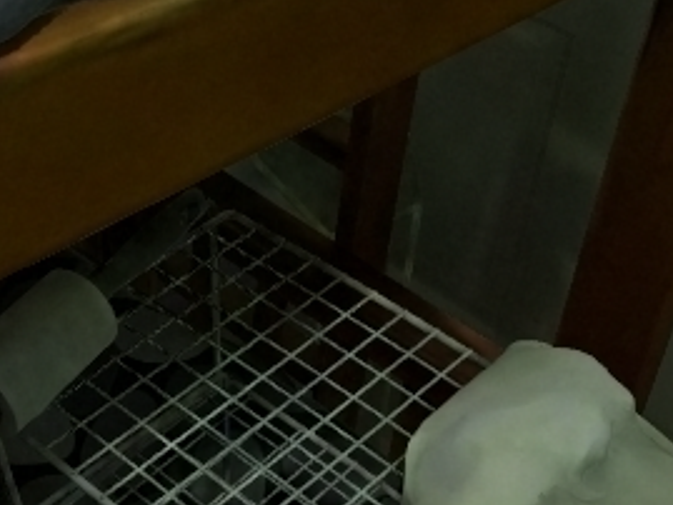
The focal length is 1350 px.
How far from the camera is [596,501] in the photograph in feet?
2.47

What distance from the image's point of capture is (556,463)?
2.468ft

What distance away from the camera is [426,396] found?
1.29 meters

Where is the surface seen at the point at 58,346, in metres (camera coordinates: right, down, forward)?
(-0.172, 0.058, 0.825)

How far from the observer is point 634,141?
1.00 m

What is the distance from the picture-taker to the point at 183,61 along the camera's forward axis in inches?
20.50

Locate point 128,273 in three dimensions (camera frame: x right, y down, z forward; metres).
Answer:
(-0.139, 0.014, 0.900)

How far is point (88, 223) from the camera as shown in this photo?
20.68 inches

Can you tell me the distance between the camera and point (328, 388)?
1.40m

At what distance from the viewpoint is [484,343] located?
4.119 feet

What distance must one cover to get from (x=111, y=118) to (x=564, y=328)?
0.68 meters

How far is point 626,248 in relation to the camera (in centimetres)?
104.6

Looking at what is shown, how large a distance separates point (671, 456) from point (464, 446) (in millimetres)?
123

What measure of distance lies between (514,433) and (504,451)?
1.1 centimetres

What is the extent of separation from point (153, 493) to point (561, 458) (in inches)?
23.73

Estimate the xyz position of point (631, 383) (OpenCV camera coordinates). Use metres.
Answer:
(0.230, 0.104, 1.096)
